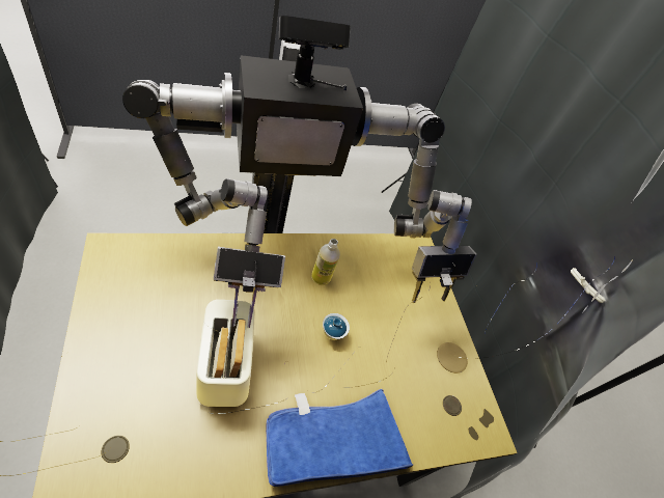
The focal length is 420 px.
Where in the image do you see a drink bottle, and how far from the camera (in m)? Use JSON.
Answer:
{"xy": [320, 274], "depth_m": 1.337}

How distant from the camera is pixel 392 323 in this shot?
4.452 ft

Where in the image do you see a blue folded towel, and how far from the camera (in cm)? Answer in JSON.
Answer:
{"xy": [320, 444], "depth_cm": 105.4}

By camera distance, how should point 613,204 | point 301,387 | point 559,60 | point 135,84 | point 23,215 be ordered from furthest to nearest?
point 23,215, point 559,60, point 613,204, point 301,387, point 135,84

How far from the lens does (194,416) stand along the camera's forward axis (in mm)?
1057

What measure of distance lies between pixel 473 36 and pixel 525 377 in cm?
144.1

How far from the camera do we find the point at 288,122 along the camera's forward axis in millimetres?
1018

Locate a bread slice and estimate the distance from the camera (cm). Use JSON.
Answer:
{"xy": [239, 351], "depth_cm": 98.1}

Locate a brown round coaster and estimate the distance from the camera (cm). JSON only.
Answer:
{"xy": [455, 361], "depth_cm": 131.8}

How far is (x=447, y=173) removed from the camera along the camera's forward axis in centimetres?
214.7

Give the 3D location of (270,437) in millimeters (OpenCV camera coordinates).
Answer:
(-153, 468, 1042)

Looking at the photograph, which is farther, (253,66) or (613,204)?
(613,204)

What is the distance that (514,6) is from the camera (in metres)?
1.609

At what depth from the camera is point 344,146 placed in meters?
1.115

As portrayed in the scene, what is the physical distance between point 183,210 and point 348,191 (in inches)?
68.73

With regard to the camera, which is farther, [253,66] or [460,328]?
[460,328]

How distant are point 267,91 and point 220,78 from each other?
164.3 centimetres

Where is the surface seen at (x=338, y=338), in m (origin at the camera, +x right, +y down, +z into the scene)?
(0.020, 0.262, 1.224)

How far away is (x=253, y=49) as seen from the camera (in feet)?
7.608

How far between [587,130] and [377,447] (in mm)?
1193

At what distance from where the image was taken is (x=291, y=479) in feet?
3.227
